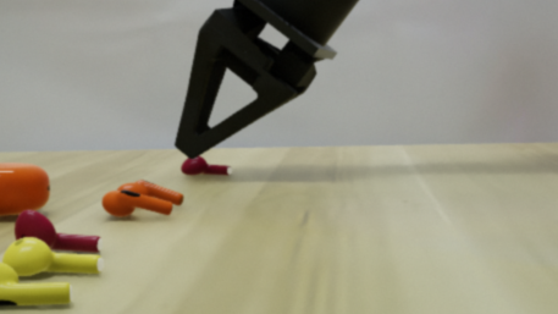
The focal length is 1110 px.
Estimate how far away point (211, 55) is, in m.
0.66
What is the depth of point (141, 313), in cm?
31.3
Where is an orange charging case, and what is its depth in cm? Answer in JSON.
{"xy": [6, 187], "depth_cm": 51.9}
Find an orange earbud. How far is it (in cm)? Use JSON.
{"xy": [116, 208], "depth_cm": 51.2}
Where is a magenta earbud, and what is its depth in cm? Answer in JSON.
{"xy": [192, 165], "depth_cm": 70.8}
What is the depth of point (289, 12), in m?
0.65
